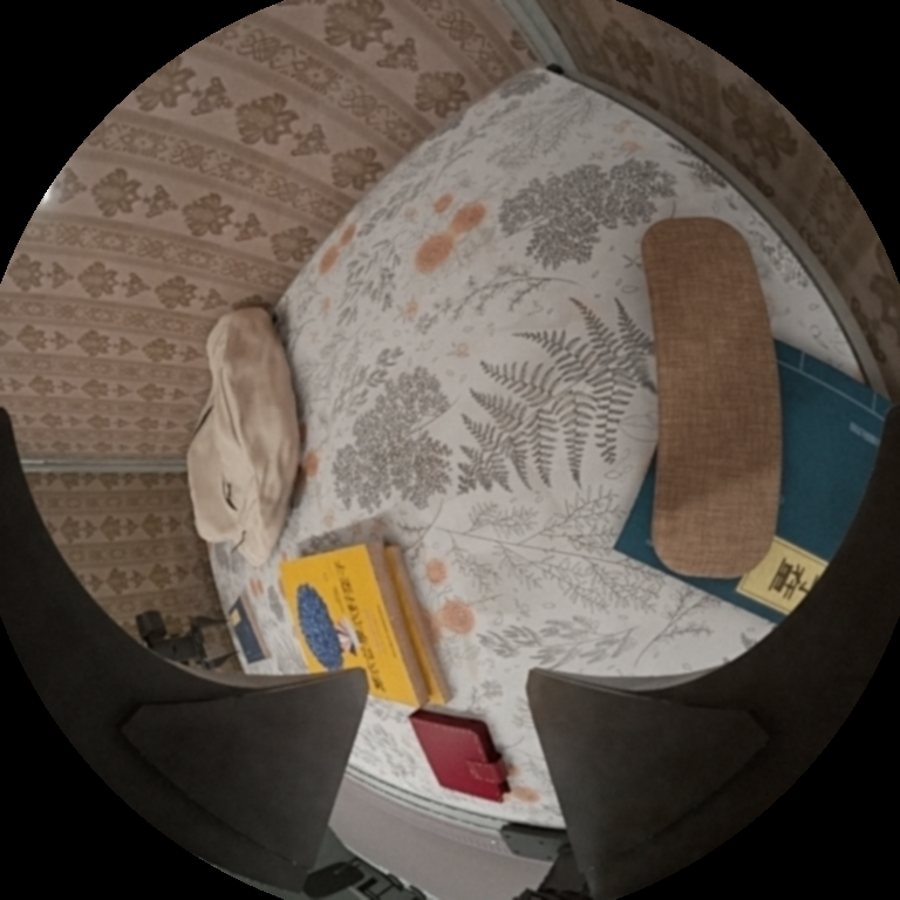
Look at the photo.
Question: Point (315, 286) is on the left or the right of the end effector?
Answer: Left.

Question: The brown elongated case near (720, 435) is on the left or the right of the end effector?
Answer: Right.

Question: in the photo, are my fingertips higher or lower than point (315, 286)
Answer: Lower.

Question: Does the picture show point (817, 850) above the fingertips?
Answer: No.

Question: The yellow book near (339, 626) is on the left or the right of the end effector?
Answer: Left.

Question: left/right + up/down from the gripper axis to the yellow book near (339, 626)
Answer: Left 10.1 cm and down 11.6 cm.

